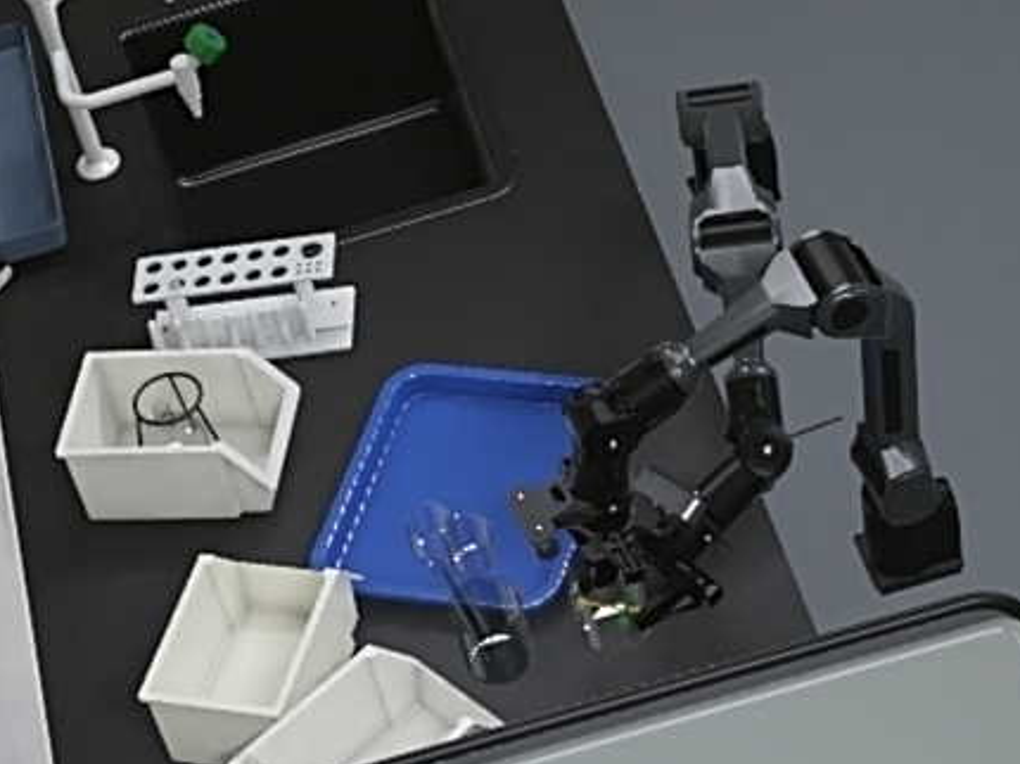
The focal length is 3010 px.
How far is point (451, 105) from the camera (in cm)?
411.7
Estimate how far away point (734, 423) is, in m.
3.121
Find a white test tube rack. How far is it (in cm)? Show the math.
Position in the image: (302, 314)
Opposite edges: (156, 314), (353, 289)
Size in pixels = sqrt((353 - 156)^2 + (314 - 289)^2) = 199 px
True size: about 24.1 cm
Distance from the camera = focal length * true size / size in pixels = 3010 * 24.1 / 199 = 364.5 cm
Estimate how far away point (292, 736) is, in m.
3.033
